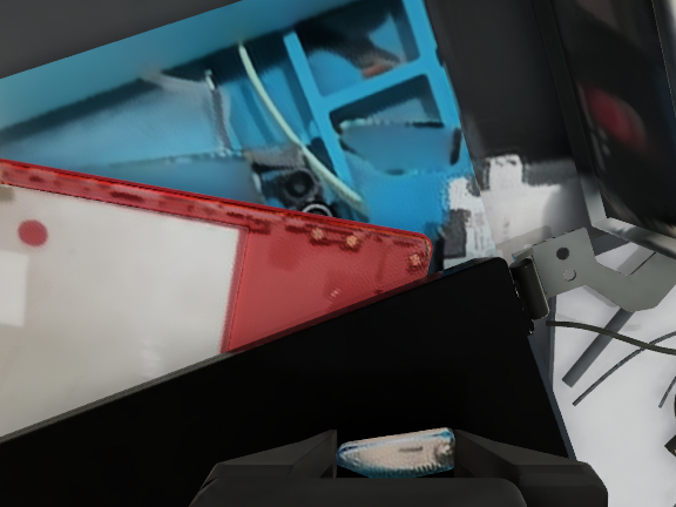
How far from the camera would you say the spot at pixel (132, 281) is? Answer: 19.4cm
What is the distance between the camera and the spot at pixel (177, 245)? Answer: 19.0cm
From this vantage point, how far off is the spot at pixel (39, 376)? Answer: 20.5cm
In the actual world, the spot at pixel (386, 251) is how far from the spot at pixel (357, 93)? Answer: 6.2cm
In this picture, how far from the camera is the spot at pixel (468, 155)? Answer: 18.2cm
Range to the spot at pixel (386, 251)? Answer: 18.7cm
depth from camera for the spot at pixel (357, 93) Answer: 17.9cm
